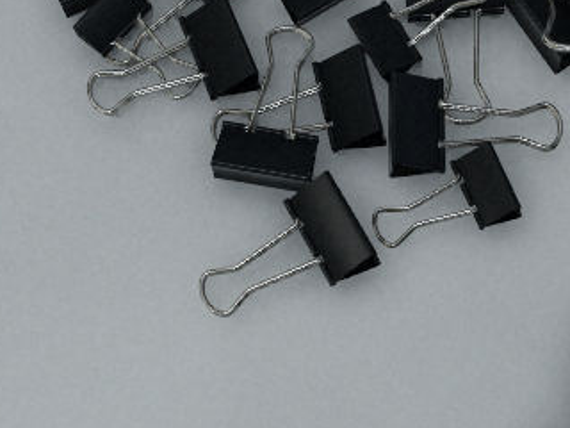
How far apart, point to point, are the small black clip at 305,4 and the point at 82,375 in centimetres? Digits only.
11.2
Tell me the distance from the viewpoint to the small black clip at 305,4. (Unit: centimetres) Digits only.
43.8
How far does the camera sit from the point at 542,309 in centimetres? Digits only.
41.3
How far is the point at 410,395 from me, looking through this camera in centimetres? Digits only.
40.8
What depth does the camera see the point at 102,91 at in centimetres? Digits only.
44.3
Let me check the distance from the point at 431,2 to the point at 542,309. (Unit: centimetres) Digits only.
8.5
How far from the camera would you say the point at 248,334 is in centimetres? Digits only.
41.6
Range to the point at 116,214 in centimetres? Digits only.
43.0
